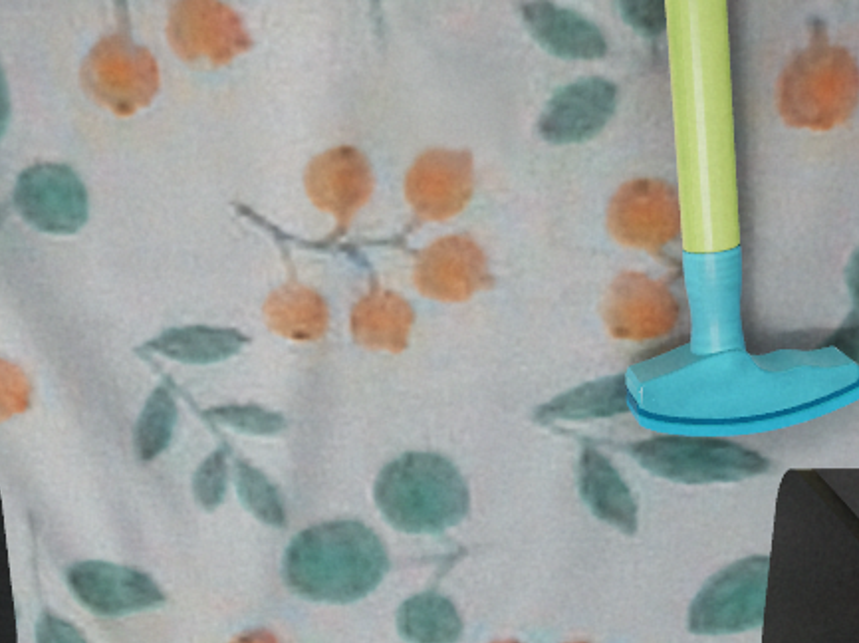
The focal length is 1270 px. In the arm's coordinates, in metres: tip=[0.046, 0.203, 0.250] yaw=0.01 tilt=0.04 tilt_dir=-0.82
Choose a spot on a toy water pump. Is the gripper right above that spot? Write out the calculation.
Toy water pump: pixel (695, 399)
Where the gripper would land: (375, 150)
Error right in the picture ≈ 0.097 m
Error up in the picture ≈ -0.071 m
Picture right, in the arm's axes = (cos(yaw), sin(yaw)) = (cos(0.01), sin(0.01)) = (1.000, 0.010)
Picture up, in the arm's axes = (-sin(yaw), cos(yaw)) = (-0.010, 1.000)
Move = error right × picture right + error up × picture up = 0.097 × (1.000, 0.010) + (-0.071) × (-0.010, 1.000) = (0.098, -0.070) m
Goal = tip + move = (0.046, 0.203) + (0.098, -0.070) = (0.144, 0.133) m
Distance to move = √(0.098² + (-0.070)²) = 0.120 m
Lined up (within 0.02 m)? 0.120 ≥ 0.02, so no
